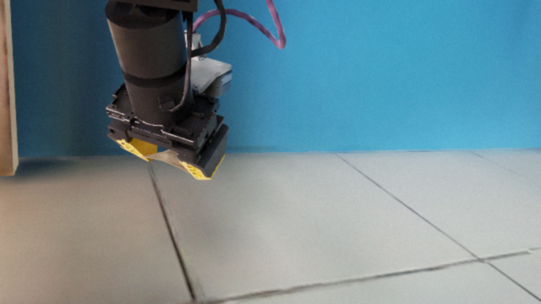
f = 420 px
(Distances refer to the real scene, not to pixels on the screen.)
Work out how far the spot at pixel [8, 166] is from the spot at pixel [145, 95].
8.5 inches.
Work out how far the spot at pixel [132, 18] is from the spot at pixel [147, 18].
0.4 inches.
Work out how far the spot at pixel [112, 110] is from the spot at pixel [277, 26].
6.8 inches.
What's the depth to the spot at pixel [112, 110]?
15.5 inches.
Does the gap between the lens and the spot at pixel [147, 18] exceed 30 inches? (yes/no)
No.
